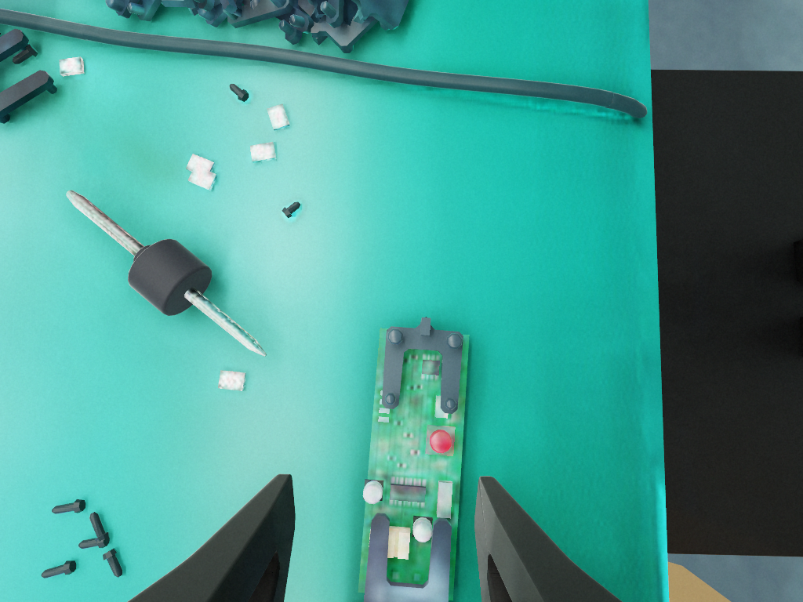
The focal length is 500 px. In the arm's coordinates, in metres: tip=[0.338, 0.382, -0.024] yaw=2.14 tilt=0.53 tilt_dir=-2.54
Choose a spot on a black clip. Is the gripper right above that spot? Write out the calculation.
Black clip: pixel (34, 81)
Where the gripper would land: (390, 463)
Offset right in the picture ≈ -0.113 m
Offset up in the picture ≈ 0.115 m
Picture right, in the arm's axes = (cos(yaw), sin(yaw)) = (cos(2.14), sin(2.14)) = (-0.539, 0.842)
Picture up, in the arm's axes = (-sin(yaw), cos(yaw)) = (-0.842, -0.539)
Move = offset right · picture right + offset up · picture up = -0.113 · (-0.539, 0.842) + 0.115 · (-0.842, -0.539) = (-0.036, -0.157) m
New position = tip + move = (0.338, 0.382) + (-0.036, -0.157) = (0.302, 0.225) m
Distance to move = √((-0.036)² + (-0.157)²) = 0.161 m
Lined up (within 0.02 m)? 0.161 ≥ 0.02, so no
